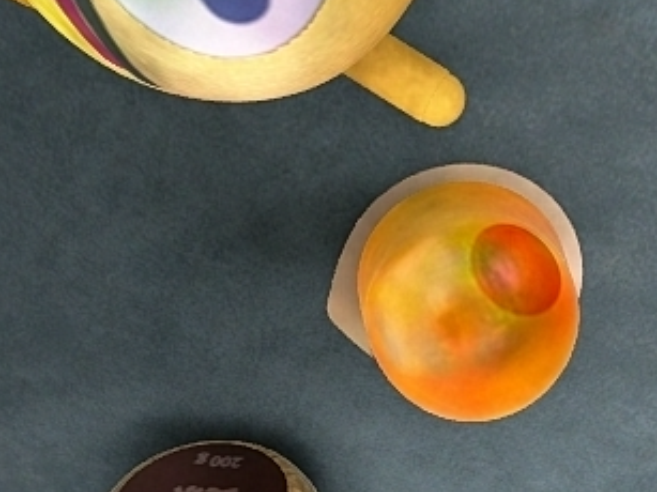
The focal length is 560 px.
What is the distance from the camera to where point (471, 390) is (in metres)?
0.153

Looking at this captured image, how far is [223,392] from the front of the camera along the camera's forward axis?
0.233 m

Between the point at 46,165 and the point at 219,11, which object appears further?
the point at 46,165

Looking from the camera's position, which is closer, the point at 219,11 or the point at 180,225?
the point at 219,11

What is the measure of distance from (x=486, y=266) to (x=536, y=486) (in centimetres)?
13.7

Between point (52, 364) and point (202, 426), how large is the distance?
64 millimetres

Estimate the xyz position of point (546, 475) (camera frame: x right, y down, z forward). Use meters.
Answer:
(0.095, 0.100, 0.228)

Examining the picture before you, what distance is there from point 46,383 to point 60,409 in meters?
0.013

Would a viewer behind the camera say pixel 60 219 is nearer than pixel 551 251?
No

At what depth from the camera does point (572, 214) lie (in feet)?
0.633

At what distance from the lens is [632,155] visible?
0.604 ft

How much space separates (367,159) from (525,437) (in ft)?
0.438

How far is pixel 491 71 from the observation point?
182 mm

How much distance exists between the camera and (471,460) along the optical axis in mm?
230

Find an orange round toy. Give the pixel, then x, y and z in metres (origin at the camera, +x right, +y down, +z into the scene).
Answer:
(465, 259), at (0.038, 0.004, 0.152)

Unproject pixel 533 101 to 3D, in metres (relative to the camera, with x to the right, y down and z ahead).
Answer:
(0.069, -0.048, 0.183)

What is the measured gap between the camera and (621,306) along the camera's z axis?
0.660ft

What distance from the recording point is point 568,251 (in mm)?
196
